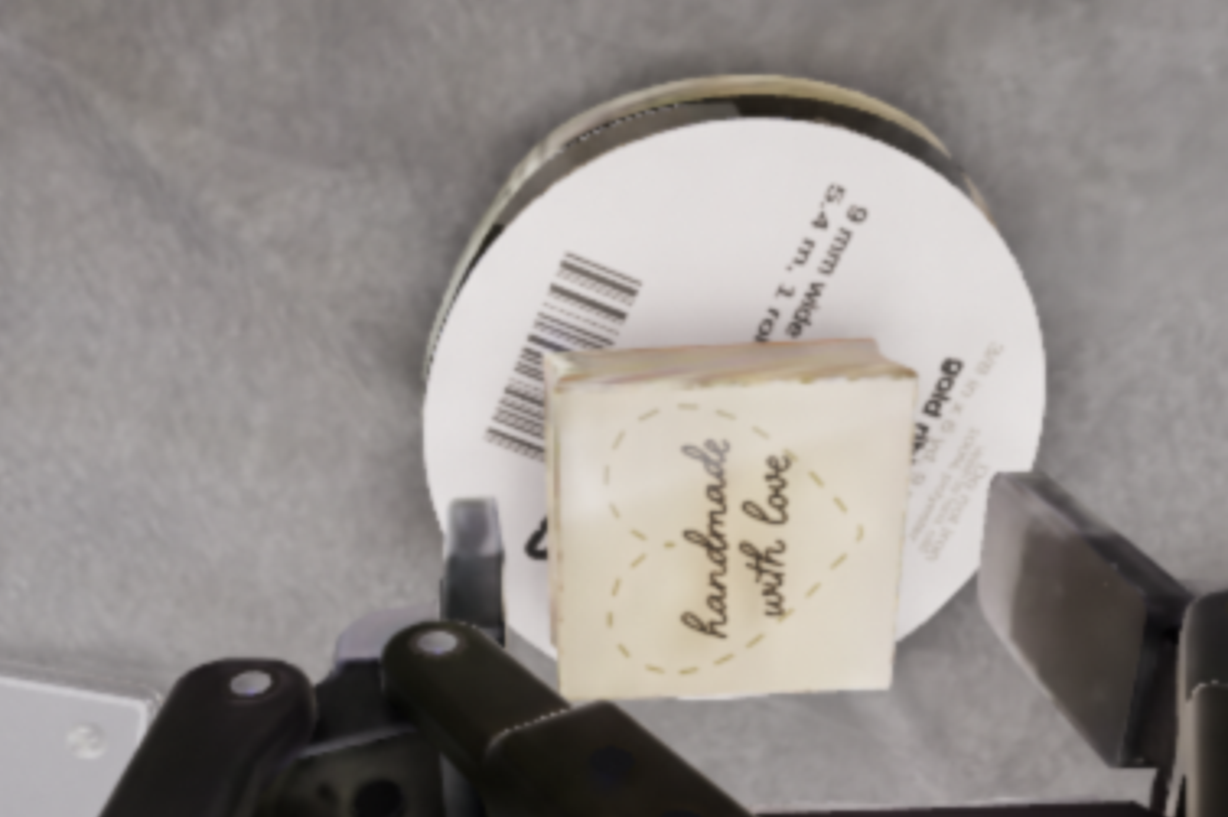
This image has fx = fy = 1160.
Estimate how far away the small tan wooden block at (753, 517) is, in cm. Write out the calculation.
Physical span ≈ 5.1 cm
Edges: (547, 523), (905, 514)
Apparent span = √((905 - 547)² + (523 - 514)²) = 358 px
Distance from the camera = focal length × physical span / apparent span = 1160 × 5.1 / 358 = 16.5 cm
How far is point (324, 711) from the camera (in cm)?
11.7
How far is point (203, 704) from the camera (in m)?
0.109
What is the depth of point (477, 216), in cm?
19.6
